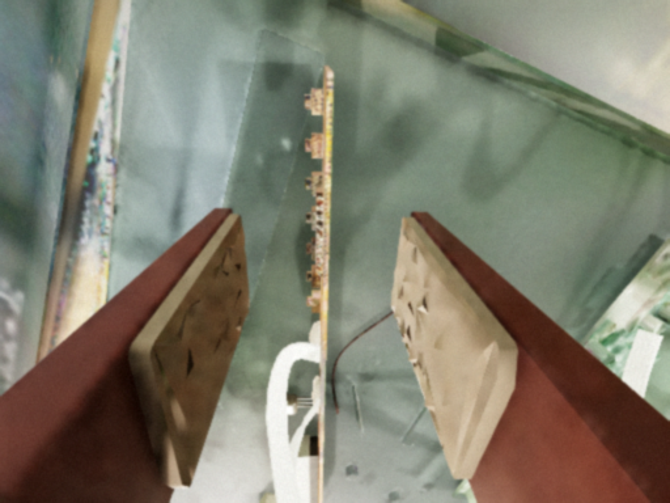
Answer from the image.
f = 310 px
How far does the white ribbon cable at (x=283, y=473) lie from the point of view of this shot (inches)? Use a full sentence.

The depth at the white ribbon cable at (x=283, y=473) is 3.3 inches.

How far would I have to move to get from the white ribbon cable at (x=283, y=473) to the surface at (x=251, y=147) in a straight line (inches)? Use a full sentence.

As the crow flies, the white ribbon cable at (x=283, y=473) to the surface at (x=251, y=147) is 3.5 inches.

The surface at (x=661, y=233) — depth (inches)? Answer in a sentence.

The distance between the camera and the surface at (x=661, y=233) comes out to 4.3 inches.

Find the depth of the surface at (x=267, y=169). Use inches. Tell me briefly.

The depth of the surface at (x=267, y=169) is 3.5 inches.

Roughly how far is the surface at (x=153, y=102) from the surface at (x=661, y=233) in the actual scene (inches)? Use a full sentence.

A string stretched from the surface at (x=153, y=102) to the surface at (x=661, y=233) would measure 6.5 inches.

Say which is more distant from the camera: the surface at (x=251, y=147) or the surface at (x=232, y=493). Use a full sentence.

Comparing the surface at (x=232, y=493) and the surface at (x=251, y=147), the more distant object is the surface at (x=232, y=493).

